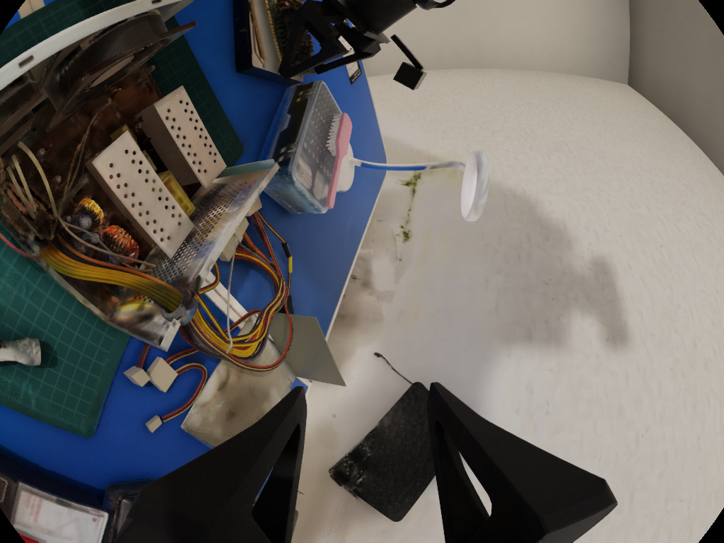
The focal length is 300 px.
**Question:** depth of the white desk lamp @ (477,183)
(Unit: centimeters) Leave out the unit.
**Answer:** 34

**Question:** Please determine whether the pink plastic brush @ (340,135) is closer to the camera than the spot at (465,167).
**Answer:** Yes.

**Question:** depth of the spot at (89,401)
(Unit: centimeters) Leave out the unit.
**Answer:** 12

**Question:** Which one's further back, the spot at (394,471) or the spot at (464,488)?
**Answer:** spot at (394,471)

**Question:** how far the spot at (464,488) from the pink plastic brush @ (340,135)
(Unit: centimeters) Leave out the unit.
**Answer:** 35

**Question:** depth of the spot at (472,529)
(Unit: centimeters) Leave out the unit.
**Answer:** 6

